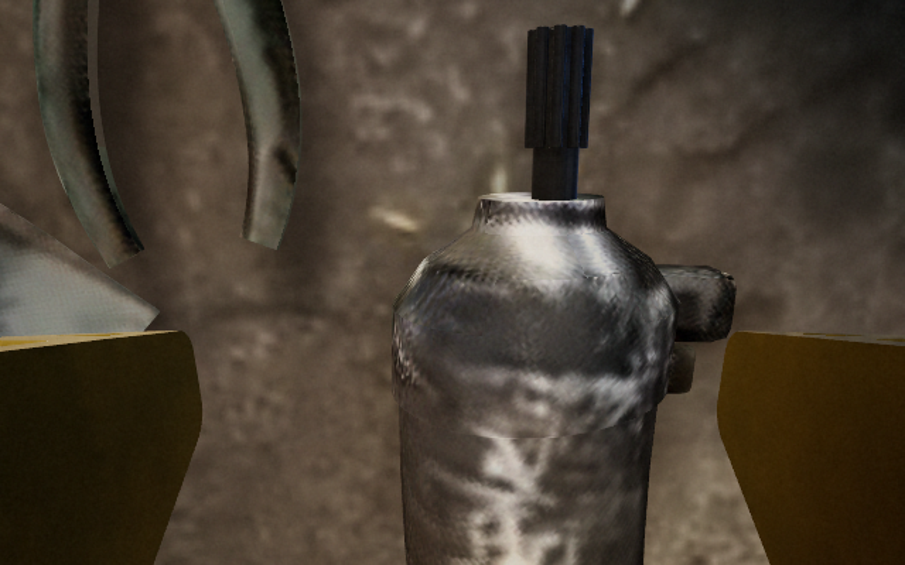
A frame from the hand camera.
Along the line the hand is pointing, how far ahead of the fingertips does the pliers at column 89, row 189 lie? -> Around 48 mm.
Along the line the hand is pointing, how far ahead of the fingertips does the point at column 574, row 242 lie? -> Around 30 mm.
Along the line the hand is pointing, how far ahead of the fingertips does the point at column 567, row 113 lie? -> Around 36 mm.
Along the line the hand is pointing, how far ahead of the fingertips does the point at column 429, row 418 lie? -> Around 18 mm.
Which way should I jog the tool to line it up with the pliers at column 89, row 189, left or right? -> Left.
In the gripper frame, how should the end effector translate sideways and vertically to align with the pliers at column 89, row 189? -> 74 mm left, 14 mm up.
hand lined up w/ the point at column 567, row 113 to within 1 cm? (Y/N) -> N.
